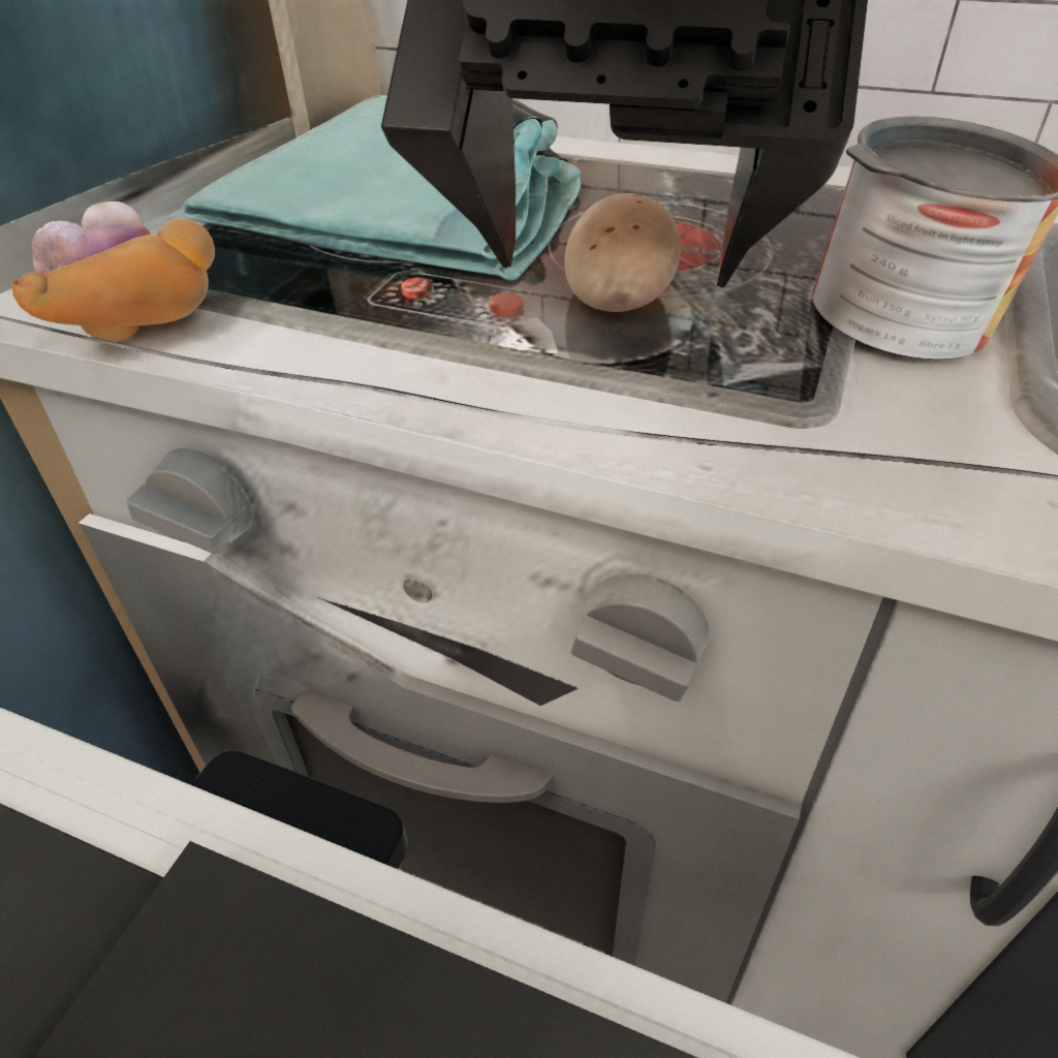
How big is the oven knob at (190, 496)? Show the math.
Actual span ≈ 4.2 cm
Edge pixels: (146, 477), (252, 522)
Span in pixels = √((252 - 146)² + (522 - 477)²) = 115 px
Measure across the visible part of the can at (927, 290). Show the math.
Actual span ≈ 5.3 cm
Edge pixels: (915, 357), (947, 192)
Span in pixels = √((947 - 915)² + (357 - 192)²) = 168 px
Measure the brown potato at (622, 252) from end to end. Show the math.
Actual span ≈ 4.0 cm
Edge pixels: (565, 252), (680, 252)
Span in pixels = 680 - 565 = 115 px
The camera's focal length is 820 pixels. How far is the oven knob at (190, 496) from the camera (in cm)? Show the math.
Distance = focal length × actual span / span in pixels = 820 × 4.2 / 115 = 29.9 cm
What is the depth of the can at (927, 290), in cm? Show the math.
Distance = focal length × actual span / span in pixels = 820 × 5.3 / 168 = 25.9 cm
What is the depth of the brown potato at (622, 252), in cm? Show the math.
Distance = focal length × actual span / span in pixels = 820 × 4.0 / 115 = 28.5 cm
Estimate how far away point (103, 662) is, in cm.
49.1
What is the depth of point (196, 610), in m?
0.381
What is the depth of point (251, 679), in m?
0.406
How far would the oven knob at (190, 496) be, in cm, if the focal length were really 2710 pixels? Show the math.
Distance = focal length × actual span / span in pixels = 2710 × 4.2 / 115 = 99.0 cm
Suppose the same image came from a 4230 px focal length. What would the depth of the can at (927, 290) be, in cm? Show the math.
Distance = focal length × actual span / span in pixels = 4230 × 5.3 / 168 = 133.4 cm
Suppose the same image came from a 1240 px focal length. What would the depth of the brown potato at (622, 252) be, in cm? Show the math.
Distance = focal length × actual span / span in pixels = 1240 × 4.0 / 115 = 43.1 cm
